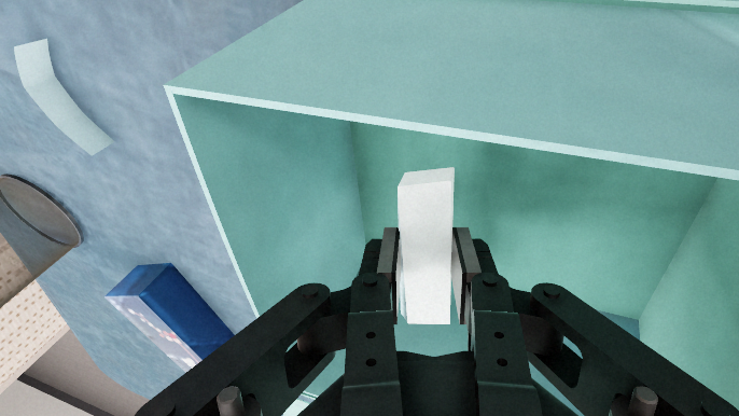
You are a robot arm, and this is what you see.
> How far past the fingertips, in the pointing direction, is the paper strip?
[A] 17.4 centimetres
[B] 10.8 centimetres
[B] 10.8 centimetres
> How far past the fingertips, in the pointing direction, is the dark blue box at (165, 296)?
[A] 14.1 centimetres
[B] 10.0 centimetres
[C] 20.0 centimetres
[A] 14.1 centimetres
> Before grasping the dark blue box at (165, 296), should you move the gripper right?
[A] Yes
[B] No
[B] No
